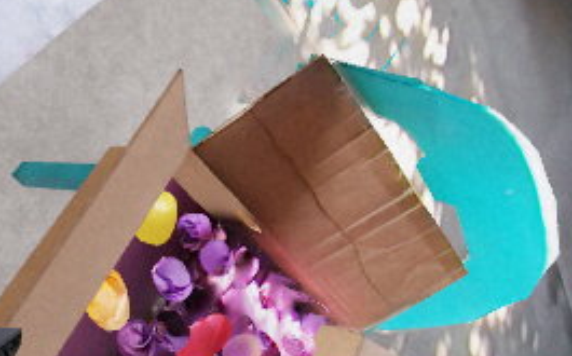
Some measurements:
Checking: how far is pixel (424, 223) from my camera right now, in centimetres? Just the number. 67.6
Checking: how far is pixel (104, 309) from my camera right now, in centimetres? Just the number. 53.5
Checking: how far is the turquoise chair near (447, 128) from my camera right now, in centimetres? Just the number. 57.8
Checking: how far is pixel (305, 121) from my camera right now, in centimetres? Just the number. 55.9
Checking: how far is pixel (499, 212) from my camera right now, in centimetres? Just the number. 68.7
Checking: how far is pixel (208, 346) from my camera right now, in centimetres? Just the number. 62.4
